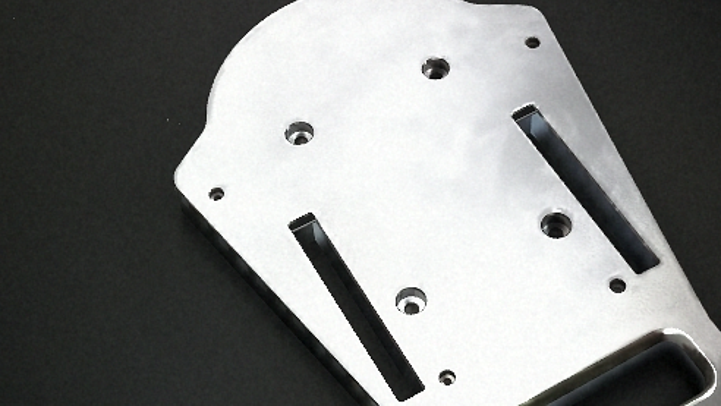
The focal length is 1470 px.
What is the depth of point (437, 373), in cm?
57.6
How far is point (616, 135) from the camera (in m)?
0.67
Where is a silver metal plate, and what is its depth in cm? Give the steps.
Pixel: (474, 208)
Edges: (296, 336), (616, 148)
Size in pixels = sqrt((616 - 296)^2 + (336 - 148)^2) = 371 px
Real size: about 16.1 cm
Depth = focal length * real size / size in pixels = 1470 * 16.1 / 371 = 63.8 cm
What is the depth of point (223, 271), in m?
0.64
